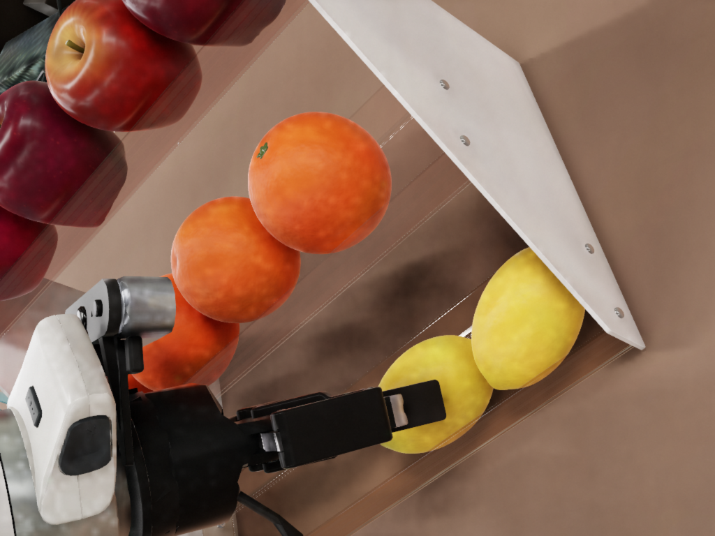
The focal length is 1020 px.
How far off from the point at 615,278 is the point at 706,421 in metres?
0.101

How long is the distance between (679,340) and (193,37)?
0.964 feet

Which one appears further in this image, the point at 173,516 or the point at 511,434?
the point at 511,434

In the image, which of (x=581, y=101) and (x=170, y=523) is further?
(x=581, y=101)

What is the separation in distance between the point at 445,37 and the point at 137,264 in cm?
49.7

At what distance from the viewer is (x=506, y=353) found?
0.539 m

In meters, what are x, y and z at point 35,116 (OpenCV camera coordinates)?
(-0.180, -0.085, 0.571)

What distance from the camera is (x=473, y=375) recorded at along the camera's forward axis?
0.575m

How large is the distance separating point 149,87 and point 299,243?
0.116 metres

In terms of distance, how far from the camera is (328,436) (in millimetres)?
493

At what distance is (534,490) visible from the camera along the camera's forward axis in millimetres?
559

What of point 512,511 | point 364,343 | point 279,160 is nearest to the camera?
point 279,160

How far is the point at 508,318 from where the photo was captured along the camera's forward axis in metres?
0.536

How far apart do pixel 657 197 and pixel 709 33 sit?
0.099m

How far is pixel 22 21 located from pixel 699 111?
1.135 m

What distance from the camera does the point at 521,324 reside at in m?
0.533

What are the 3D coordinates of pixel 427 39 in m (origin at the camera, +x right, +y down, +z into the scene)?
(0.040, -0.130, 0.582)

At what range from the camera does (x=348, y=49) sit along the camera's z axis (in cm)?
84.7

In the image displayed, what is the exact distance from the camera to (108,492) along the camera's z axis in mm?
467

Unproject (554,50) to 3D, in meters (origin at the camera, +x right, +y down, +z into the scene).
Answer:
(0.128, -0.141, 0.662)

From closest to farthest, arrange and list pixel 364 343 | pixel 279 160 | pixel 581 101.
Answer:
pixel 279 160 < pixel 581 101 < pixel 364 343

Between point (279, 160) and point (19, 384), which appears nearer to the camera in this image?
point (19, 384)

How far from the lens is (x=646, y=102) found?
0.590 metres
